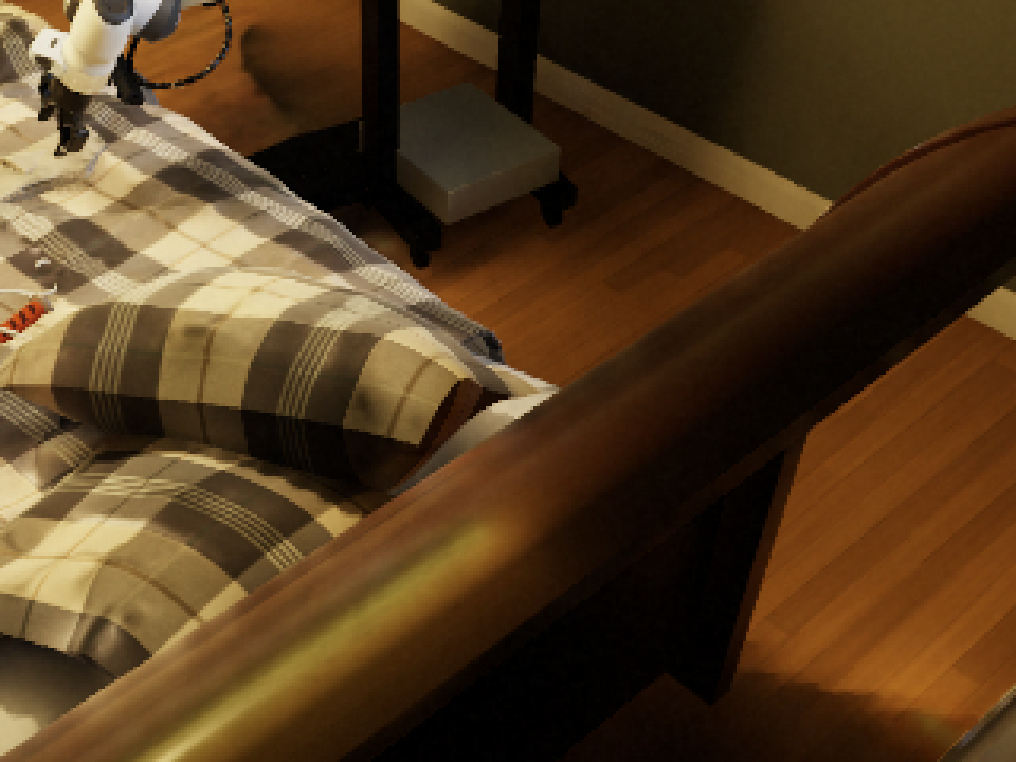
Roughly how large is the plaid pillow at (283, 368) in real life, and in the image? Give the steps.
Physical size: about 59.6 cm
Opposite edges: (57, 322), (482, 410)
Size in the image = sqrt((482 - 57)^2 + (410 - 322)^2) = 434 px
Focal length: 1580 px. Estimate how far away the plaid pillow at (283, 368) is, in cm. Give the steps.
Depth = focal length * physical size / size in the image = 1580 * 59.6 / 434 = 217.0 cm
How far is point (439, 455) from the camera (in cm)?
229.7
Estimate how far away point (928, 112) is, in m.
3.286
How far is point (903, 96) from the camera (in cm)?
331.5
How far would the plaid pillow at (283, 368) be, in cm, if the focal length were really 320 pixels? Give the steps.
Depth = focal length * physical size / size in the image = 320 * 59.6 / 434 = 43.9 cm
